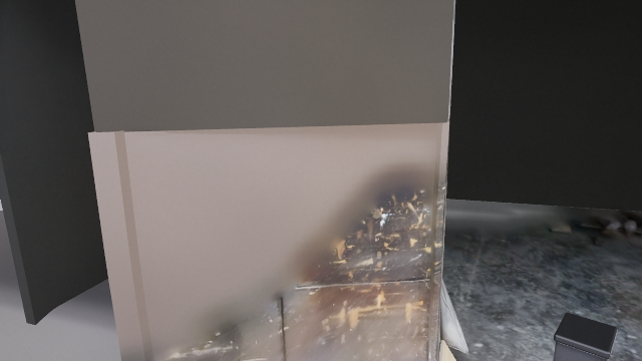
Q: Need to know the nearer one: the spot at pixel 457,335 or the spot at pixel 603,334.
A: The spot at pixel 603,334.
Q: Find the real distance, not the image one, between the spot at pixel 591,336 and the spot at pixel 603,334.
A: 3.3 cm.
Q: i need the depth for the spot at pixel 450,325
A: 231.1 cm.
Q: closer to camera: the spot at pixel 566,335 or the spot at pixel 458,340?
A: The spot at pixel 566,335.
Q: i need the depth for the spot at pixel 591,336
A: 94.1 cm.
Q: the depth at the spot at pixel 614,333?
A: 95.2 cm.
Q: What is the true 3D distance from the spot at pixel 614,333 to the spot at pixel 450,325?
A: 143.7 cm.
